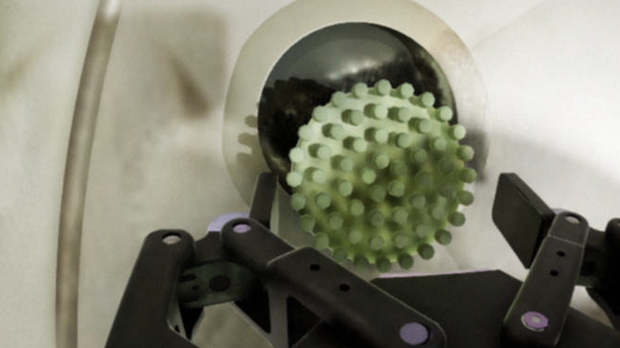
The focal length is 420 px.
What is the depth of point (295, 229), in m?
0.168
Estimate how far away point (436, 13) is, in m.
0.171
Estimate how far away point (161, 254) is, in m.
0.097
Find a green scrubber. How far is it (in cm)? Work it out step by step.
Pixel: (357, 164)
Edges: (349, 258), (413, 95)
Span in pixels = sqrt((413 - 349)^2 + (258 - 95)^2) = 175 px
Physical span: about 6.0 cm
Distance = focal length * physical span / span in pixels = 420 * 6.0 / 175 = 14.4 cm
